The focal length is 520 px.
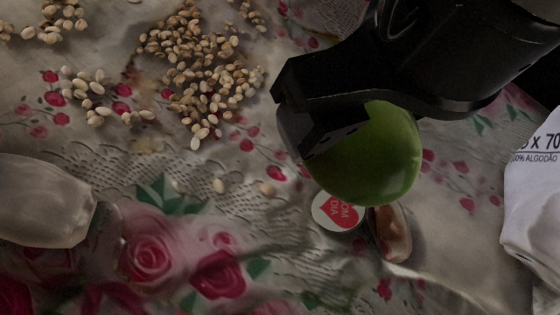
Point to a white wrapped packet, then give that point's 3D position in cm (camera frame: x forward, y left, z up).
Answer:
(51, 198), at (29.3, 12.9, -2.3)

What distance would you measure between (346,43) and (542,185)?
250mm

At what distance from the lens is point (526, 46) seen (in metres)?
0.188

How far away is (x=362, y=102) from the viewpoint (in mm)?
234

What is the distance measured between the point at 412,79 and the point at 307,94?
0.046 meters

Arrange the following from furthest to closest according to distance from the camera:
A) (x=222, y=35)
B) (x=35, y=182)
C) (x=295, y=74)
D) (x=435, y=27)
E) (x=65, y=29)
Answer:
(x=222, y=35)
(x=65, y=29)
(x=35, y=182)
(x=295, y=74)
(x=435, y=27)

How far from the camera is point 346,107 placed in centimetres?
23.0

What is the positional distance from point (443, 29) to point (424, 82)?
0.028m

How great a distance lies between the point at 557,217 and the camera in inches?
14.74

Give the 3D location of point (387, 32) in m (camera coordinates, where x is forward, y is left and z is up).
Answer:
(0.196, -0.040, 0.047)

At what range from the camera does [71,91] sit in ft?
1.136

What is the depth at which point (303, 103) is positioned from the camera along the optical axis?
0.214 meters

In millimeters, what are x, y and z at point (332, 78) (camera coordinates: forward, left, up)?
(217, -22, 33)

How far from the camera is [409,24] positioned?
0.649 ft

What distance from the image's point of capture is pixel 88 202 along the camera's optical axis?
30.3 cm

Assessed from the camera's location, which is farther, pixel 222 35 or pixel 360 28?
pixel 222 35

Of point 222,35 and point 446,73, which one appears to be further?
point 222,35

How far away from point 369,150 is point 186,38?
0.601 feet
